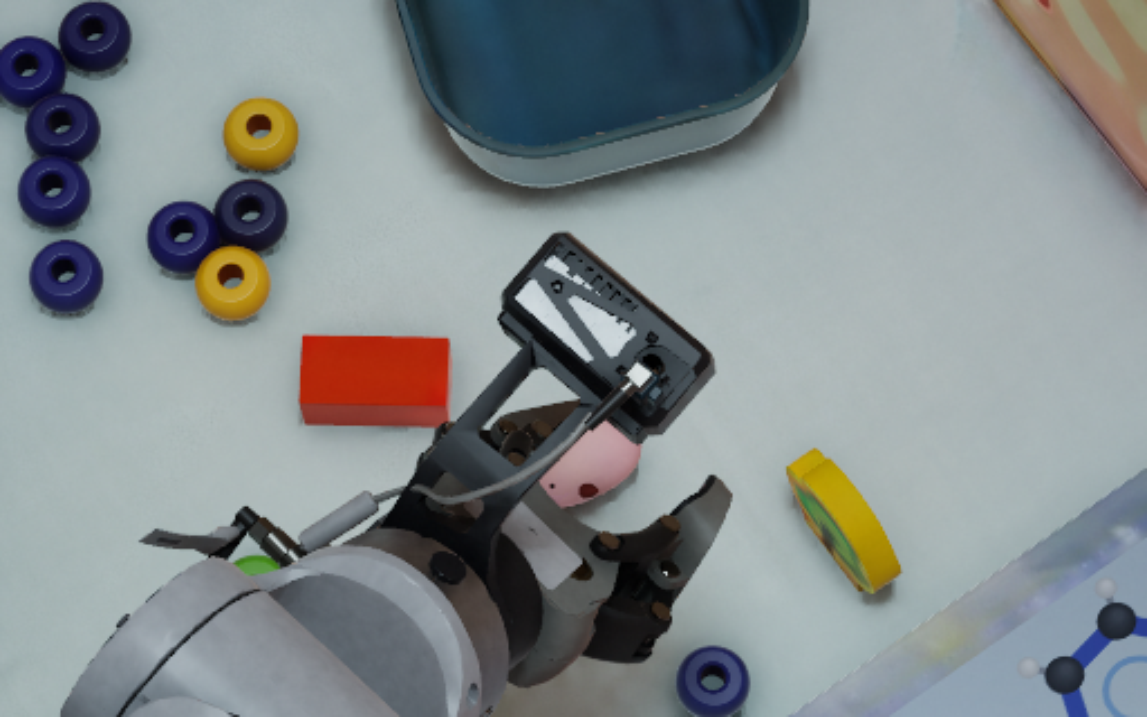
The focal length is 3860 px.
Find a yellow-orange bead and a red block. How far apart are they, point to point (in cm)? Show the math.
Yellow-orange bead: pixel (216, 303), depth ≈ 157.6 cm
Red block: pixel (348, 395), depth ≈ 155.0 cm
Gap in the image plane ≈ 6.7 cm
Depth gap = 157.6 − 155.0 = 2.6 cm
Distance = √(gap in the image plane² + depth gap²) = √(6.7² + 2.6²) = 7.2 cm
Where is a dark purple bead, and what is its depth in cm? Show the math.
Location: (267, 229)
Edge pixels: (213, 216), (288, 216)
Size in pixels = 288 − 213 = 75 px
Actual size ≈ 3.1 cm
Distance from the camera = focal length × actual size / size in pixels = 3860 × 3.1 / 75 = 159.5 cm
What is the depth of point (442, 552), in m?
1.24
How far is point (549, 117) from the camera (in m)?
1.62
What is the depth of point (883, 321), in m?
1.59
